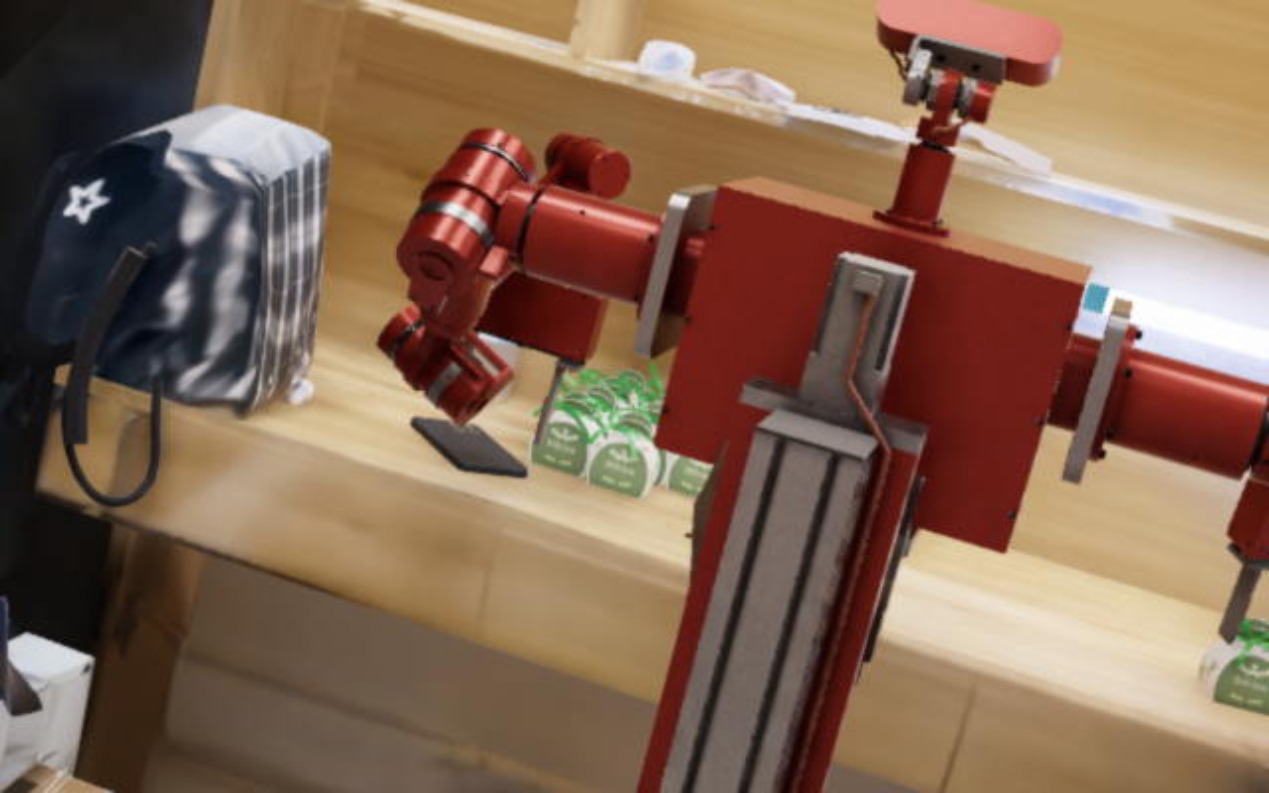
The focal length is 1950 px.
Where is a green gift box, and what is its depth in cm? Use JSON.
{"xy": [621, 453], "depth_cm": 227.5}
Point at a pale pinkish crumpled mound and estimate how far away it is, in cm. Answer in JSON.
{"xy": [754, 90], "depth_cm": 228.6}
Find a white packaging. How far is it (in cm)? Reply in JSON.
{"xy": [792, 108], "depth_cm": 224.0}
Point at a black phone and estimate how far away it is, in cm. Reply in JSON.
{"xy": [464, 445], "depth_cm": 227.6}
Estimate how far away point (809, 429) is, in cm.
142.7
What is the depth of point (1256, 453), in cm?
156.5
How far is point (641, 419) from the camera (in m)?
2.297
